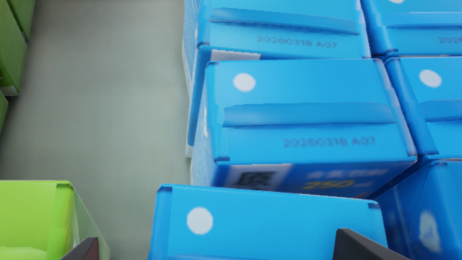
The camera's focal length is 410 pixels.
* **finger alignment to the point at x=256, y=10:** Right 2.1 centimeters; up 5.3 centimeters
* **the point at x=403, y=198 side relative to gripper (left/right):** Right
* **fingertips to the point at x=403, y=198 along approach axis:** 3.4 centimeters
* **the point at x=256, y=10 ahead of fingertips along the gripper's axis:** 7.1 centimeters
